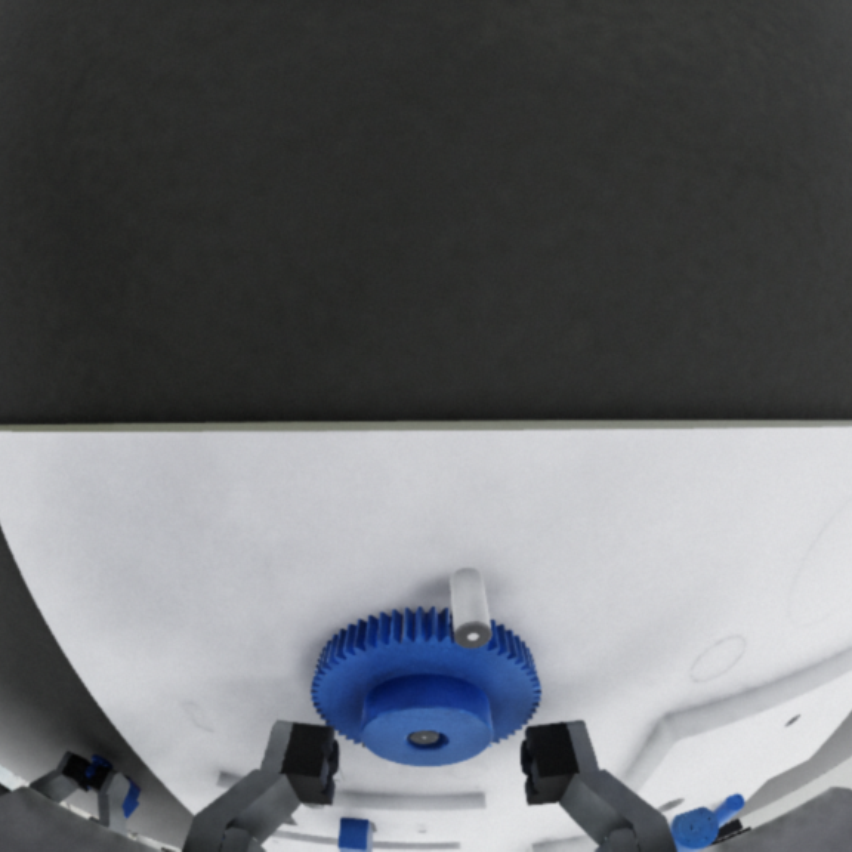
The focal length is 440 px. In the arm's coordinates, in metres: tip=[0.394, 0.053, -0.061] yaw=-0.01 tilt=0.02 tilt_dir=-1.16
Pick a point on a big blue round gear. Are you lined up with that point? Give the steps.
Big blue round gear: pixel (383, 687)
Going straight down, the gripper lands at: (429, 670)
Offset right in the picture: about -0.011 m
Offset up in the picture: about 0.015 m, ignoring height (the point only appears below the landing spot because of the viewpoint)
Picture right, in the arm's axes = (cos(yaw), sin(yaw)) = (cos(-0.01), sin(-0.01)) = (1.000, -0.010)
Picture up, in the arm's axes = (-sin(yaw), cos(yaw)) = (0.010, 1.000)
Move = offset right * picture right + offset up * picture up = -0.011 * (1.000, -0.010) + 0.015 * (0.010, 1.000) = (-0.011, 0.015) m
Goal = tip + move = (0.394, 0.053) + (-0.011, 0.015) = (0.383, 0.068) m
Length of the move = sqrt((-0.011)^2 + 0.015^2) = 0.019 m
Lined up (within 0.02 m)? 0.019 < 0.02, so yes
